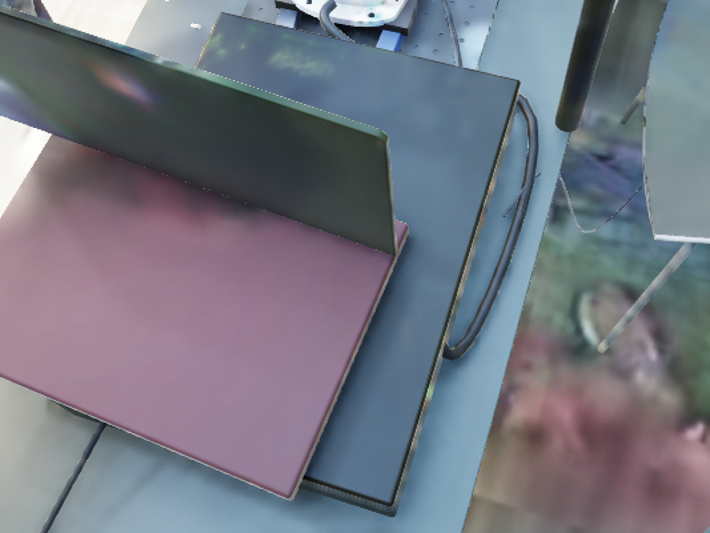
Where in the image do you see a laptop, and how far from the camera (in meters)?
(152, 275), 0.868 meters

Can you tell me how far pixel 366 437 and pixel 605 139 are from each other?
1276 millimetres

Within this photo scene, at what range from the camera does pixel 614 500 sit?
1590mm

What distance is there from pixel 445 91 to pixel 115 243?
1.272 ft

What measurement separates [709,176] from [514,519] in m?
0.699

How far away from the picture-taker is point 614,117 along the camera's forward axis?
1907 millimetres

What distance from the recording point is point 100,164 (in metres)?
0.920

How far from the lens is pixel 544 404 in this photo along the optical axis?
1.669 metres

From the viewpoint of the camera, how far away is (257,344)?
83.3 cm

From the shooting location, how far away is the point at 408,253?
88.4cm

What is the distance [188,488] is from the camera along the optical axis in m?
0.897

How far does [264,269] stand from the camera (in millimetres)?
862

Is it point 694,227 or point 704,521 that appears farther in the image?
point 704,521

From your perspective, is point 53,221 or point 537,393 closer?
point 53,221

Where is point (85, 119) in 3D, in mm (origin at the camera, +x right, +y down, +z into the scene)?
(-263, -144, 859)

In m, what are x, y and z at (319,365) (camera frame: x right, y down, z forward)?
(-0.034, 0.093, 0.820)

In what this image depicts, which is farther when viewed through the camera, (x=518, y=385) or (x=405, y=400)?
(x=518, y=385)

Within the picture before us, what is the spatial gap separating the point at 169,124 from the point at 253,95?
144 mm
